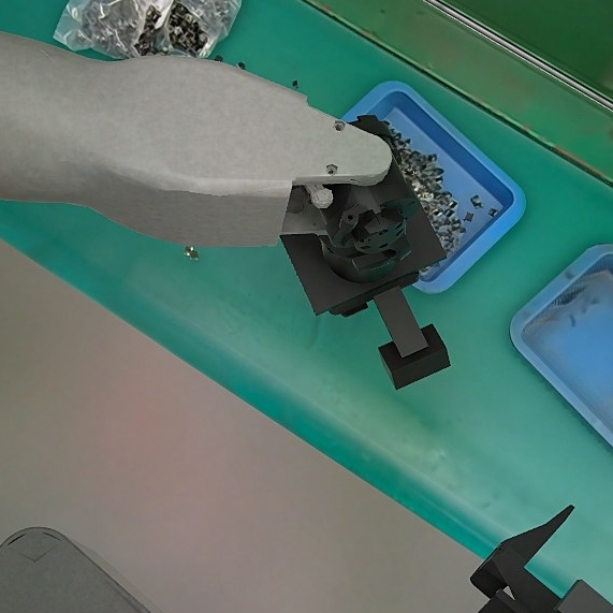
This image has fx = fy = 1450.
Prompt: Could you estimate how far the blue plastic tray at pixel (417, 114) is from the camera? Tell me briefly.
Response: Its depth is about 1171 mm.

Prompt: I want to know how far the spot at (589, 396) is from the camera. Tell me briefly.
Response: The spot at (589, 396) sits about 1113 mm away.

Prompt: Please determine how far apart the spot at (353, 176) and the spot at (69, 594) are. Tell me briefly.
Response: Close to 853 mm.

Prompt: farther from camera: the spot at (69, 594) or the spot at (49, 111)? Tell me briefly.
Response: The spot at (69, 594) is farther.

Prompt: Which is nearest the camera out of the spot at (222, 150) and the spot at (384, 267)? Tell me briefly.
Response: That's the spot at (222, 150).

